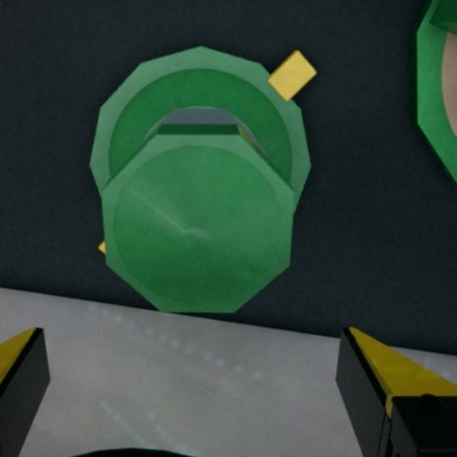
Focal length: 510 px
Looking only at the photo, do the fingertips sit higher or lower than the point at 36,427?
In the photo, the fingertips appear higher than the point at 36,427.
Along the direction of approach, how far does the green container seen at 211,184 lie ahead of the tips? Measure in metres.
Around 0.034 m forward.
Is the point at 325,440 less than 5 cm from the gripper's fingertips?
Nope.
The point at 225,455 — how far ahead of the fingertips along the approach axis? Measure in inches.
The point at 225,455 is 1.1 in ahead.
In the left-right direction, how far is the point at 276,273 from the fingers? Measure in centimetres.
About 2.6 cm to the right.
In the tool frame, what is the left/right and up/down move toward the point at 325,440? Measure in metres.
In the end effector's frame, pointing the fingers straight at the point at 325,440 calls for a shift of 0.051 m to the right and 0.072 m down.
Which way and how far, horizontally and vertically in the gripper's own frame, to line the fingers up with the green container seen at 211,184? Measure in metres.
The gripper should go 0.003 m to the right and 0.039 m up.
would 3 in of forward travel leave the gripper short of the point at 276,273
Nope.
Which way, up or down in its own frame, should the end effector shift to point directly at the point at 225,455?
In the gripper's own frame, pointing straight at the point at 225,455 requires the gripper to move down.
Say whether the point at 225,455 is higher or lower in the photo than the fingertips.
In the photo, the point at 225,455 appears lower than the fingertips.
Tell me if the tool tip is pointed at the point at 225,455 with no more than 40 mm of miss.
Nope.
